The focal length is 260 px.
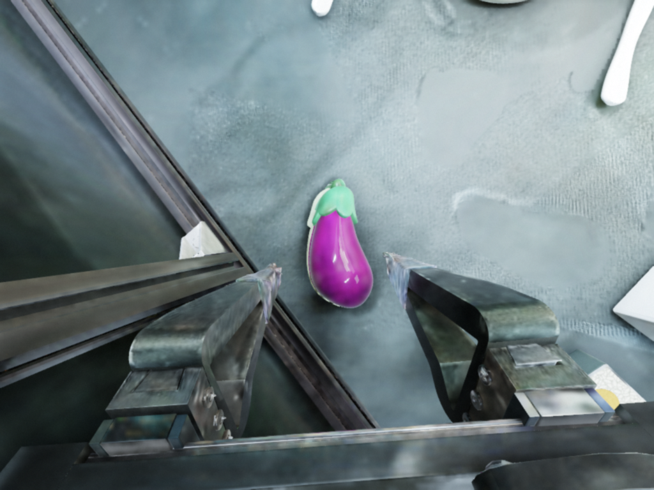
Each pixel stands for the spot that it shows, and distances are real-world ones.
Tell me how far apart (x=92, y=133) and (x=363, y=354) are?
0.255 meters

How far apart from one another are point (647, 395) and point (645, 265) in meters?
0.083

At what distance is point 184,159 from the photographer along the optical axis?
20.4 centimetres

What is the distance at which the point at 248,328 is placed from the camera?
0.118 metres

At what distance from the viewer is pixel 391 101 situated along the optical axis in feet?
0.599

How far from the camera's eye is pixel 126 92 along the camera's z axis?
0.209m

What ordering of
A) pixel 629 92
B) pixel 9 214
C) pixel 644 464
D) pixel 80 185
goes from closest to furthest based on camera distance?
pixel 644 464 < pixel 9 214 < pixel 80 185 < pixel 629 92

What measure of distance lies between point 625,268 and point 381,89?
0.195m

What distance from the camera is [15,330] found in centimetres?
6.1

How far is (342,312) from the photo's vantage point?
192 millimetres

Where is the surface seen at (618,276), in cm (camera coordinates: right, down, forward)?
(18.5, 2.0, 16.8)

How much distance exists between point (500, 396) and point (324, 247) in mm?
109

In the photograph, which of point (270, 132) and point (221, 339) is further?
point (270, 132)

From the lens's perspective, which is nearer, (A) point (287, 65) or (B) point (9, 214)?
(B) point (9, 214)

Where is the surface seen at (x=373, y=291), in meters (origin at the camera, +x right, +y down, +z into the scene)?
(0.033, 0.033, 0.189)

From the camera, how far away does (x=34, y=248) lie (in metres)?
0.102

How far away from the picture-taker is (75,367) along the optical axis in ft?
0.290
